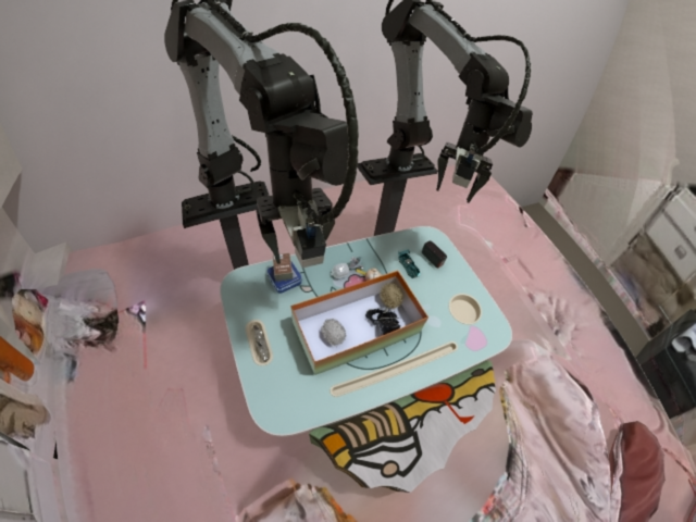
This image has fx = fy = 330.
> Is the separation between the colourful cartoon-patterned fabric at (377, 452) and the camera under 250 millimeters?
No.
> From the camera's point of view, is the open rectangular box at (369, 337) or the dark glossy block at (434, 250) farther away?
The dark glossy block.
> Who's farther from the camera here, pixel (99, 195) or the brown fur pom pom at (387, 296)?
Pixel (99, 195).
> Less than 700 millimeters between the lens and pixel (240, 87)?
Yes.
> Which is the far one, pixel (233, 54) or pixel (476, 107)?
Pixel (476, 107).
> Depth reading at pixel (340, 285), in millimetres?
733 millimeters.
